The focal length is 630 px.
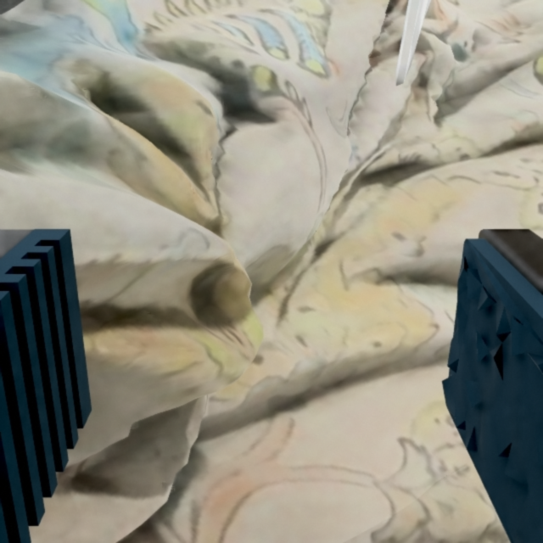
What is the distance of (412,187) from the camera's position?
341 mm

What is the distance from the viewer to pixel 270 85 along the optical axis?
0.858ft

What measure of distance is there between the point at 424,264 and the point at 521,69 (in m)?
0.193

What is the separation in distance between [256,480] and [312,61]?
204 mm

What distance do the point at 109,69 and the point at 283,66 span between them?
84mm

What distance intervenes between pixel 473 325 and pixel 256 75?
0.716 feet

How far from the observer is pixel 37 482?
2.41 inches

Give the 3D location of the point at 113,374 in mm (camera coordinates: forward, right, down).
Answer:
(156, -39, 26)

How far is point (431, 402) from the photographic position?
25.3 centimetres

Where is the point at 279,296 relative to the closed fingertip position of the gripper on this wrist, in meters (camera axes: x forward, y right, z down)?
(0.213, 0.005, 0.005)

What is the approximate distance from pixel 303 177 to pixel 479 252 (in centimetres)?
17.8

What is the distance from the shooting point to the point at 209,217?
7.99 inches

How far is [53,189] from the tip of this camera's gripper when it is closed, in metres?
0.083

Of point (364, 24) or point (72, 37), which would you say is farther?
point (364, 24)

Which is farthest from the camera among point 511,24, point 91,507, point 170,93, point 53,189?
point 511,24

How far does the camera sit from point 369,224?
32.1 cm

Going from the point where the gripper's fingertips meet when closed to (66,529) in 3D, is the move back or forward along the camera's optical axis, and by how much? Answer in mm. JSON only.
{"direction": "forward", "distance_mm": 99}

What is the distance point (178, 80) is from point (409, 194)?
15.7 cm

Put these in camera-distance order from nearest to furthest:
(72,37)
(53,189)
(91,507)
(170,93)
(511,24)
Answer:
(53,189) → (91,507) → (170,93) → (72,37) → (511,24)

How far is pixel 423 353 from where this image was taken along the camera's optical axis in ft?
0.882

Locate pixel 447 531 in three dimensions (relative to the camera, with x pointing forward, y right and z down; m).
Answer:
(0.216, 0.060, 0.089)

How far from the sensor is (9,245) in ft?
0.217

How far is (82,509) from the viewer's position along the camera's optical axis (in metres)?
0.182

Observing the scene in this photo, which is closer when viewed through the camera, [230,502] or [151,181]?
[151,181]

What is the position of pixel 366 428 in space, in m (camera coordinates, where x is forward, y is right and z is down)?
(0.244, 0.037, 0.061)

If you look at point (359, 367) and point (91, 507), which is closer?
point (91, 507)

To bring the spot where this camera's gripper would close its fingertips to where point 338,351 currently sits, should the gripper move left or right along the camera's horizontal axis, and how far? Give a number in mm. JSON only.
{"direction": "right", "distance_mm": 28}
